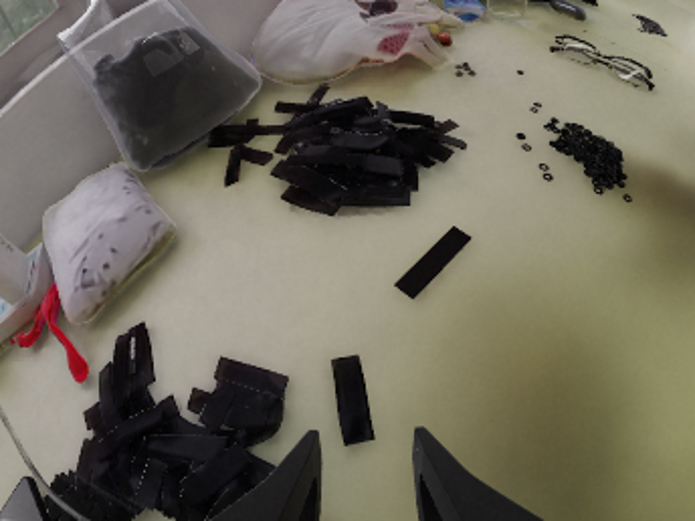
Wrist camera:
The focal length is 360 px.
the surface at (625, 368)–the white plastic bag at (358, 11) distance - 17 inches.
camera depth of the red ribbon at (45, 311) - 9 inches.
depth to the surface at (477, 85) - 13 inches.
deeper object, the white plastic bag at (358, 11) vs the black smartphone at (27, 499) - The white plastic bag.
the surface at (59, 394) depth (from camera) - 8 inches.
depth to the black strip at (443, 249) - 8 inches.
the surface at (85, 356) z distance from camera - 9 inches.
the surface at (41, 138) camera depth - 11 inches.
